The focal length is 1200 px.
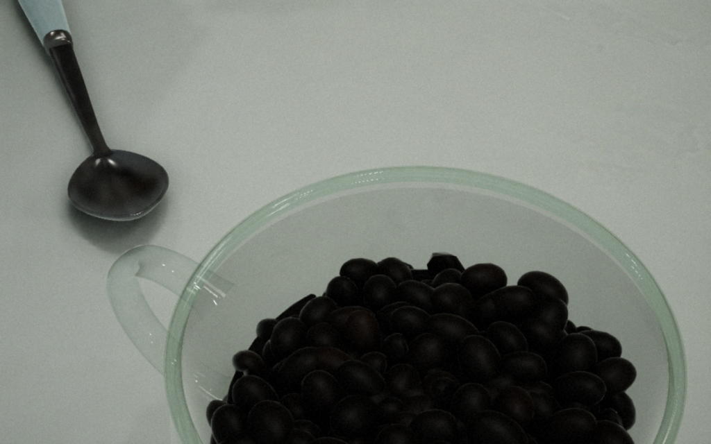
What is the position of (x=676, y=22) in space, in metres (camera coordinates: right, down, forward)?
(0.106, -0.066, 0.396)

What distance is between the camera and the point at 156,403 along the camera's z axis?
0.946 feet

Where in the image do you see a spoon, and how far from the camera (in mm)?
[132, 193], 336 mm

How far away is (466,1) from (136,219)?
0.470 feet

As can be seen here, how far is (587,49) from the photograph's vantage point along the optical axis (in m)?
0.386

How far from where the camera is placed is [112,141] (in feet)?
1.170

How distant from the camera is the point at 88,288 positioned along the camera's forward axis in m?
0.315

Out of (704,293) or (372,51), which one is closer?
(704,293)

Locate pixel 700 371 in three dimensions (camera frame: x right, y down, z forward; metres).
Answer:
(0.085, 0.037, 0.293)

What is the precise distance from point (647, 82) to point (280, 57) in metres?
0.116

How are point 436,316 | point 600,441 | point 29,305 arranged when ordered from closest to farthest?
1. point 600,441
2. point 436,316
3. point 29,305

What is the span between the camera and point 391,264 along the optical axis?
242 mm

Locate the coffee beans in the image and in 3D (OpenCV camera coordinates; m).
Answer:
[332,402], at (-0.004, 0.032, 0.214)

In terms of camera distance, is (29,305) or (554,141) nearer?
(29,305)

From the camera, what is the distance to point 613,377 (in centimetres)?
21.7

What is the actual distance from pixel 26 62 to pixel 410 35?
125mm

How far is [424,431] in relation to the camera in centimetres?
20.8

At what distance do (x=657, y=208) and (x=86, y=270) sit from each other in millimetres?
158

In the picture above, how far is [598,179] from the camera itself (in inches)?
13.48
